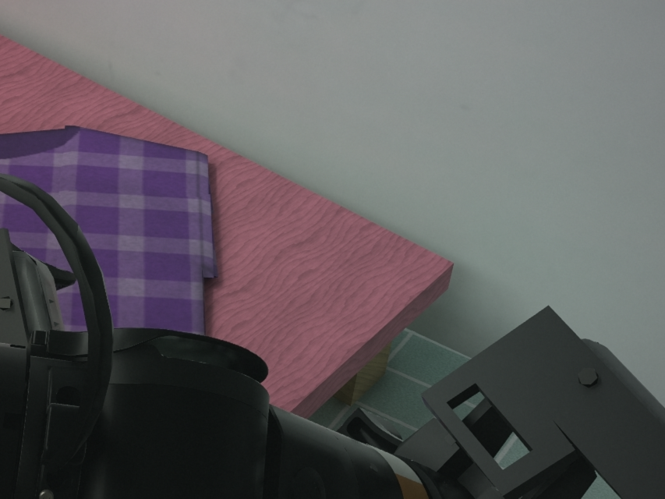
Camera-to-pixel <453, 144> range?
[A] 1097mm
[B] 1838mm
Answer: A
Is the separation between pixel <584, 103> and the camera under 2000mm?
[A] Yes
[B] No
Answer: A
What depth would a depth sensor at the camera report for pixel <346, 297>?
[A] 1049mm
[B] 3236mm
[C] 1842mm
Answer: A
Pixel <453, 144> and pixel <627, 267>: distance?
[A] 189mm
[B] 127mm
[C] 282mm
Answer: B
